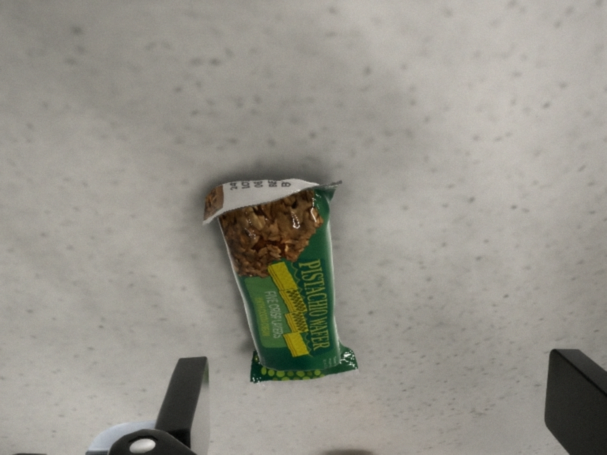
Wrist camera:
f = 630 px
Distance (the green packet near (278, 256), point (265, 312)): 3.7 cm
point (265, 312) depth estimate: 26.8 cm
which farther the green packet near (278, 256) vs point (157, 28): the green packet near (278, 256)
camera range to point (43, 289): 28.2 cm
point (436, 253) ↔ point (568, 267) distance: 6.8 cm
